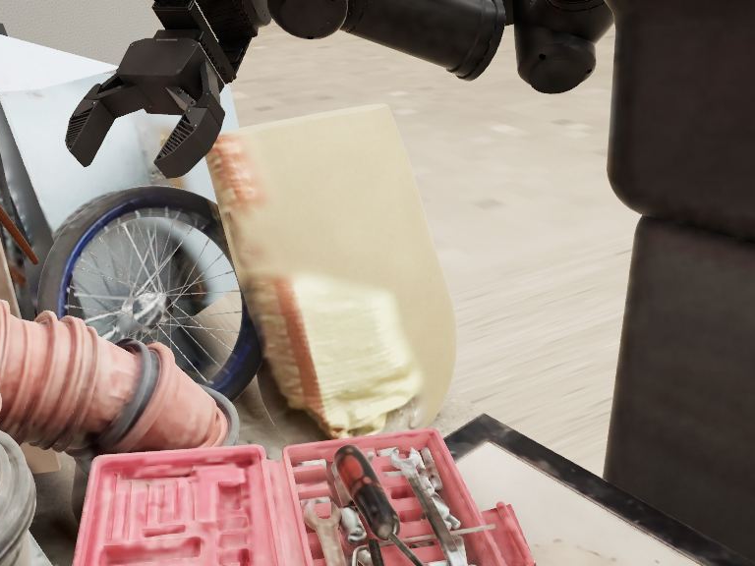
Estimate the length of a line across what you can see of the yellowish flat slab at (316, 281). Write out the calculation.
True span ≈ 40.7 cm
Edge pixels: (244, 298), (437, 253)
Apparent span = √((437 - 244)² + (298 - 253)²) = 198 px
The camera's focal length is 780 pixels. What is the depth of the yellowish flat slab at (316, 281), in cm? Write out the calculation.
Depth = focal length × true span / apparent span = 780 × 40.7 / 198 = 160.3 cm
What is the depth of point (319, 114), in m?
1.635
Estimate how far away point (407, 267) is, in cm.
155.0
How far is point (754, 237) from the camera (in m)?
0.491
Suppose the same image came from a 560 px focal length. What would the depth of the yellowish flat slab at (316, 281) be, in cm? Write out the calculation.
Depth = focal length × true span / apparent span = 560 × 40.7 / 198 = 115.1 cm
